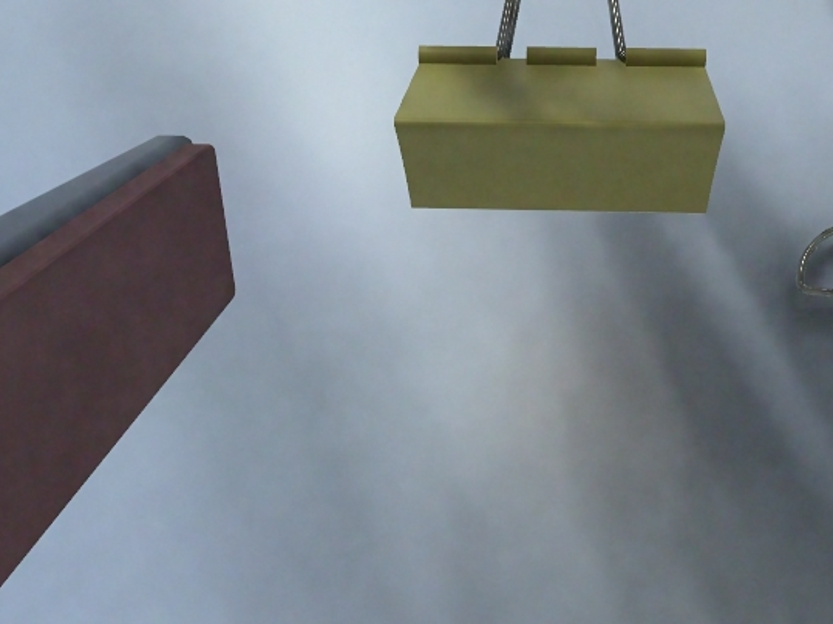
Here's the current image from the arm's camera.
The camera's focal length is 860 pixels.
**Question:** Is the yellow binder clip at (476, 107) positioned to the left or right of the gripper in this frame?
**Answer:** left

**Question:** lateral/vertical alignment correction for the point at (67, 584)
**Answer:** Move the gripper 4.4 inches to the left and 4.5 inches down.

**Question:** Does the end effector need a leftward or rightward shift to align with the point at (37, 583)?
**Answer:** Left, that's it.

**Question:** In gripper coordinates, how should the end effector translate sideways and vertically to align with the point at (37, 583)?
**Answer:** The sideways and vertical offset from the gripper's axis to the point at (37, 583) is 4.7 inches to the left and 4.5 inches down.

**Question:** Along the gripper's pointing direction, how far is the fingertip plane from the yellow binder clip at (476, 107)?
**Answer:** Roughly 1.1 inches ahead of the tips.

